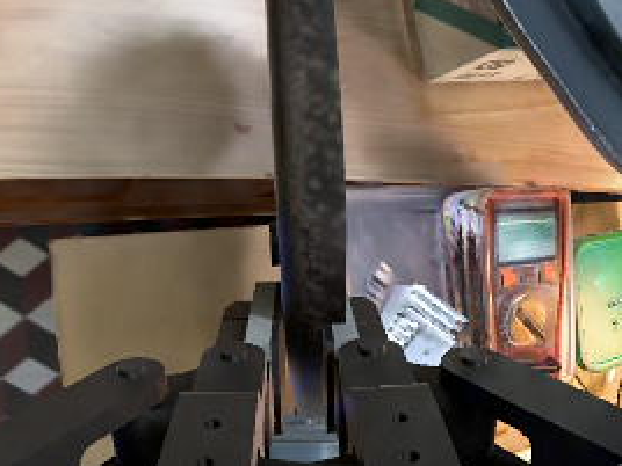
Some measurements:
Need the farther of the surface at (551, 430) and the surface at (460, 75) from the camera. surface at (460, 75)
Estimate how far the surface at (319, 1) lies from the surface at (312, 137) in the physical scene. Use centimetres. 2.6
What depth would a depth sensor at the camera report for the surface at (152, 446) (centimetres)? 10.7
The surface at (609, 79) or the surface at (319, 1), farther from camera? surface at (609, 79)
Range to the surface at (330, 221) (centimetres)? 11.6
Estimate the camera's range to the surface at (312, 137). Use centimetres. 11.2
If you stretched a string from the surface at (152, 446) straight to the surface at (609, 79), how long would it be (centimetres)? 38.6
